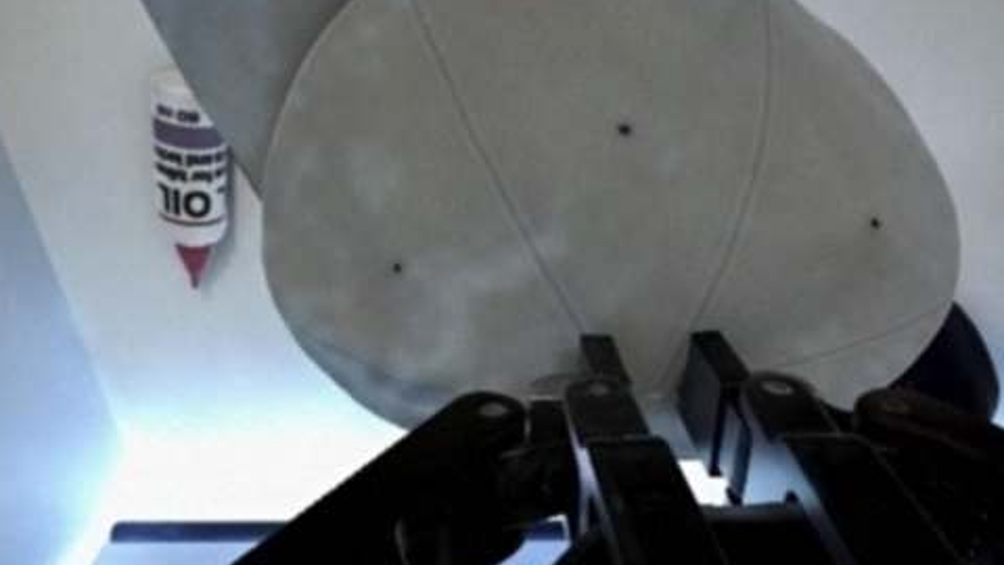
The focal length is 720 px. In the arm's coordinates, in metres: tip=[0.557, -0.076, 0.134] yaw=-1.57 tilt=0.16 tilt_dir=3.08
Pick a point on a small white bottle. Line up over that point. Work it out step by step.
Small white bottle: at (176, 109)
Going straight down, the gripper lands at: (592, 181)
Error right in the image ≈ -0.222 m
Error up in the image ≈ -0.025 m (as if seen from straight overhead; perspective puts the point's pixel above the landing spot)
Image right, in the arm's axes = (cos(yaw), sin(yaw)) = (cos(-1.57), sin(-1.57)) = (0.001, -1.000)
Image up, in the arm's axes = (-sin(yaw), cos(yaw)) = (1.000, 0.001)
Move = error right × image right + error up × image up = -0.222 × (0.001, -1.000) + (-0.025) × (1.000, 0.001) = (-0.025, 0.222) m
Target = tip + move = (0.557, -0.076) + (-0.025, 0.222) = (0.532, 0.146) m
Distance to move = √((-0.025)² + 0.222²) = 0.223 m
Lined up already (within 0.02 m)? 0.223 ≥ 0.02, so no
